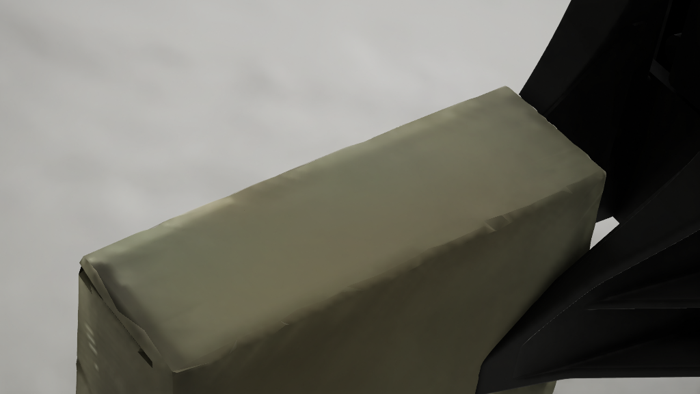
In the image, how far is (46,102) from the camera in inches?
21.20

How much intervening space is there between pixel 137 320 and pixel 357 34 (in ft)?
0.98

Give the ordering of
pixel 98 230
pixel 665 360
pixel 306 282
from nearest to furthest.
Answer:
1. pixel 306 282
2. pixel 665 360
3. pixel 98 230

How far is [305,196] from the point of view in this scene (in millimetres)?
345

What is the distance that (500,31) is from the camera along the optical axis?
0.61m

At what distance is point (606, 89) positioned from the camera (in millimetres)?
407

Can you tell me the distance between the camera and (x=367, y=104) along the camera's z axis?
56.3 cm

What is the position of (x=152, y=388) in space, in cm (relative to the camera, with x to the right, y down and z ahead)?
(-4.0, 3.9, 31.4)

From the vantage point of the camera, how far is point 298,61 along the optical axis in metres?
0.58

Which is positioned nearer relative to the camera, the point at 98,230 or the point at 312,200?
the point at 312,200

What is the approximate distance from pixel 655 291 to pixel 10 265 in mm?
204

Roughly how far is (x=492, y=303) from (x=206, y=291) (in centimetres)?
7.8

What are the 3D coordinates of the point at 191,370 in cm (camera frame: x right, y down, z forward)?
(-3.2, 3.4, 30.8)

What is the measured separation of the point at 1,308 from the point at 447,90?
0.19 m

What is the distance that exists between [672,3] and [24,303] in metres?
0.21

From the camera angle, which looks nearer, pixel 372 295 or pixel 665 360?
pixel 372 295

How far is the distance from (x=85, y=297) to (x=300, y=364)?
48 mm

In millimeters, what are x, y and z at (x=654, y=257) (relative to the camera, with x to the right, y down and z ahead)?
(75, 15, 382)

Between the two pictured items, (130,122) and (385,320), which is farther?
(130,122)

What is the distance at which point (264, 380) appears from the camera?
12.83 inches

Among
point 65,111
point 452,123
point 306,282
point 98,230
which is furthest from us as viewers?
point 65,111

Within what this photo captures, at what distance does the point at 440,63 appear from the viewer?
589 mm

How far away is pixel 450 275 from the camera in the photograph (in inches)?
13.68
